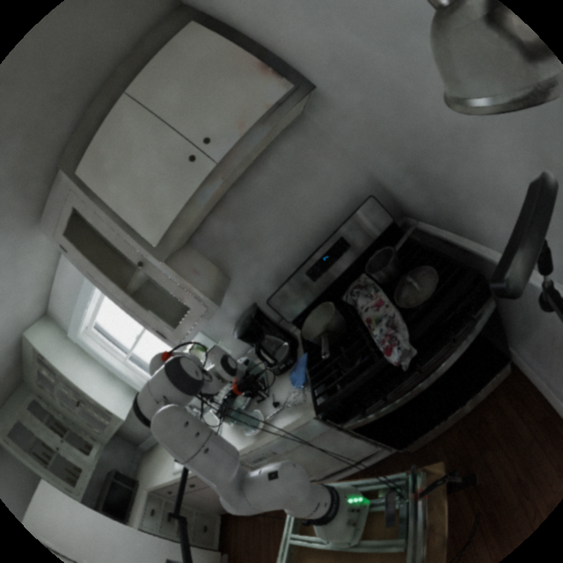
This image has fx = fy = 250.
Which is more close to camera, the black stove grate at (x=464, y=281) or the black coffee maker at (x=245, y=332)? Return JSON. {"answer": "black stove grate"}
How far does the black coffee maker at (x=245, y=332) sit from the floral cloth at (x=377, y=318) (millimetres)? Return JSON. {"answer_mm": 604}
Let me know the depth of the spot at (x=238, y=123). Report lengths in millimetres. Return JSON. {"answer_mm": 737}
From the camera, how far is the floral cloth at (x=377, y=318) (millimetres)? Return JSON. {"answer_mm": 851}
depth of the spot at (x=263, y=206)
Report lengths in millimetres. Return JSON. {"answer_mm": 1193}
